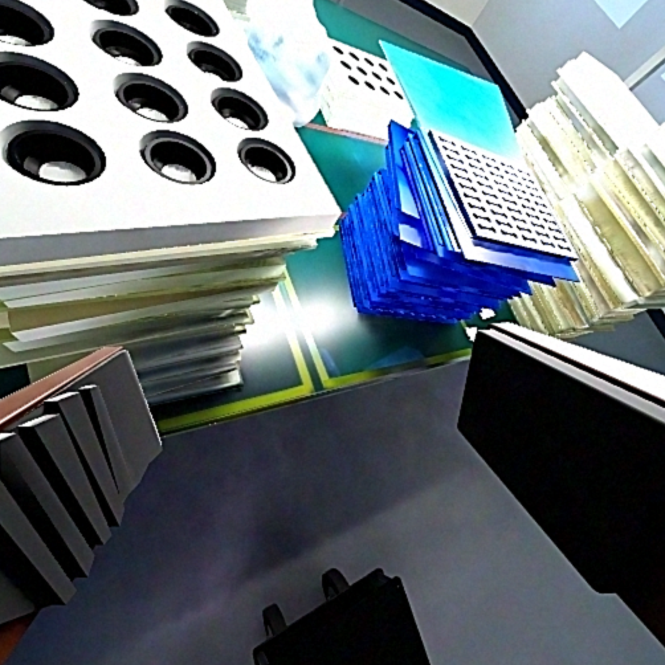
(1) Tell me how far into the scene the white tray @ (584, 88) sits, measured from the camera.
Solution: 95.3 cm
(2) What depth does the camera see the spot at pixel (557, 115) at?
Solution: 104.8 cm
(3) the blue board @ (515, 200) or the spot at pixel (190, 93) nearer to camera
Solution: the spot at pixel (190, 93)
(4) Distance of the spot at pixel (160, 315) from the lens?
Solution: 27.8 cm
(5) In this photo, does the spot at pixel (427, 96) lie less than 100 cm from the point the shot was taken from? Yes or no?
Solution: yes
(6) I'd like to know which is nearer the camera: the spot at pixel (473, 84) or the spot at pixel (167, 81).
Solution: the spot at pixel (167, 81)
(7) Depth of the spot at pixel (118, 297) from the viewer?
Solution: 22.4 cm
